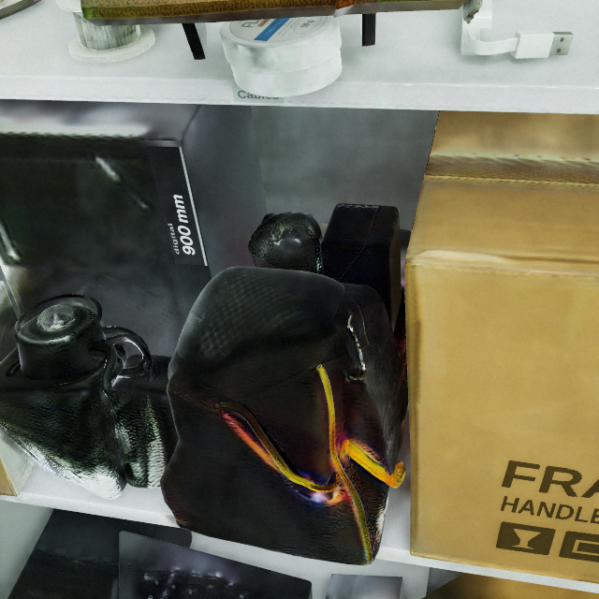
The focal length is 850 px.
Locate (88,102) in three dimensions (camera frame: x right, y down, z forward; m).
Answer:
(-0.172, -0.161, 0.694)

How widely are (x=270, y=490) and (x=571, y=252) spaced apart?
0.313 meters

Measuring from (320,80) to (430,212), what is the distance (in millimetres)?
142

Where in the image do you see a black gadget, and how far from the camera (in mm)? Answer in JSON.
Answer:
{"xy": [109, 410], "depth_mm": 735}

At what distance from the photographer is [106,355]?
2.324 feet

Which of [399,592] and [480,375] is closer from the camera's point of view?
[480,375]

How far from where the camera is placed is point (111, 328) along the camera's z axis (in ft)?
2.435

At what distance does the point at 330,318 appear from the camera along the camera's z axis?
0.608 meters

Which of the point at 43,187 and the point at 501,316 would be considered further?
the point at 43,187

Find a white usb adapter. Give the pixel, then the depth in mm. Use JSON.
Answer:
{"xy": [480, 38], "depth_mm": 479}

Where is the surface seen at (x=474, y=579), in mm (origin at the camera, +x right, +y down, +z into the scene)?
(197, 316, 957)

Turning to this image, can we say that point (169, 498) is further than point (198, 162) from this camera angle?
Yes

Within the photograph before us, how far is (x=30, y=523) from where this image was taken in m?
1.146

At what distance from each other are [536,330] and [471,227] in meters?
0.078

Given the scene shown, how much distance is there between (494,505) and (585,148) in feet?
0.910

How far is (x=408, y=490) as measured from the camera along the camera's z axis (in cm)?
77.5

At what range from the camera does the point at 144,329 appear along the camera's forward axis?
768 mm

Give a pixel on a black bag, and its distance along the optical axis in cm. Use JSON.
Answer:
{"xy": [266, 349], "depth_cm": 59.6}

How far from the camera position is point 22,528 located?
3.701 feet

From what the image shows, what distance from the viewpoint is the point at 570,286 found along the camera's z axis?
20.25 inches
